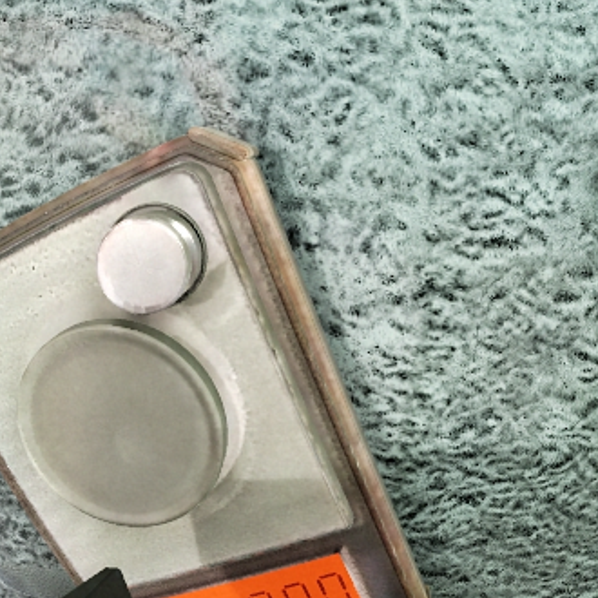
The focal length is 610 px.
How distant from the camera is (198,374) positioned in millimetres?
112

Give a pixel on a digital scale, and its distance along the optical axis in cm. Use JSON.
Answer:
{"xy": [240, 424], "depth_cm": 12.0}

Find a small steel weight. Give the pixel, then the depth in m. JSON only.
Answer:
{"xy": [145, 285], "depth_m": 0.102}

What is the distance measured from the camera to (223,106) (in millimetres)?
123

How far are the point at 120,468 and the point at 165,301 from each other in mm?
40

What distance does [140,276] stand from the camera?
0.335ft

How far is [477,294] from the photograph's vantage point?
128mm

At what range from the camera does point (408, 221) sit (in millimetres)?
125

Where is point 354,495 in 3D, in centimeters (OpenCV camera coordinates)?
(1.2, 4.2, 12.7)

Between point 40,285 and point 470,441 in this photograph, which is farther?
point 470,441

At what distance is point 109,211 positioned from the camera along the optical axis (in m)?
0.111

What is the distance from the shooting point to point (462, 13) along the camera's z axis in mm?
114

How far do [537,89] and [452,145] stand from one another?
2.2 centimetres

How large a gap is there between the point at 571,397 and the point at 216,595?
0.327ft

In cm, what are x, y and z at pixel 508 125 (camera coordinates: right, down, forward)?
(4.2, -3.7, 11.9)

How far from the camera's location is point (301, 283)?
0.122 meters

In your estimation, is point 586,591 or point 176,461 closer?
point 176,461
